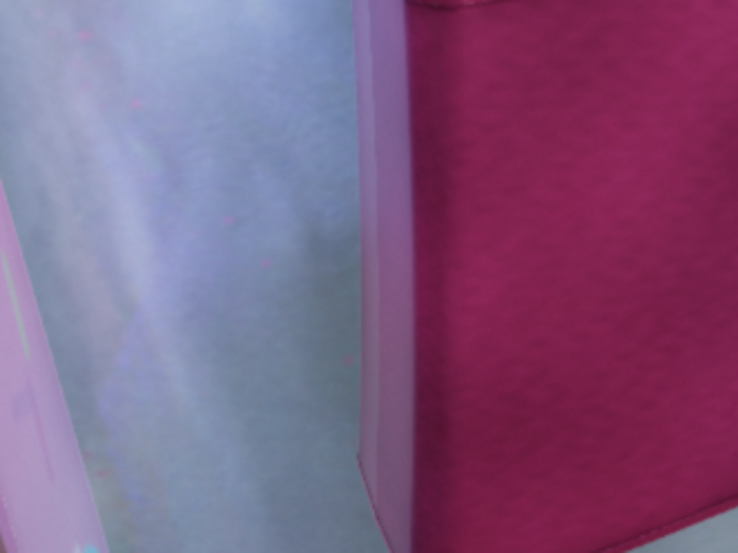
<question>the depth at the pink wallet near (612,183) (inches)? Roughly is fine. Use a full sentence.</question>
<answer>The camera sees the pink wallet near (612,183) at a depth of 9 in.</answer>
<question>Of the two, the spot at (629,522) and the spot at (487,154), which one is farther back? Use a full sentence.</question>
<answer>Ranking the spot at (629,522) and the spot at (487,154) by depth, the farther comes out as the spot at (629,522).</answer>
<question>Please report the distance between the lens and the spot at (632,480). (Unit: inches) Roughly is fine. Use a full sentence.</question>
<answer>The distance between the lens and the spot at (632,480) is 10 in.</answer>
<question>distance camera the spot at (641,183)
(Unit: inches) Roughly is fine. Use a full sentence.</question>
<answer>Measured from the camera, the spot at (641,183) is 9 in away.</answer>
<question>What's the camera depth reading for the spot at (618,545) (inches)? Roughly is fine. Use a full sentence.</question>
<answer>In camera coordinates, the spot at (618,545) has a depth of 10 in.</answer>
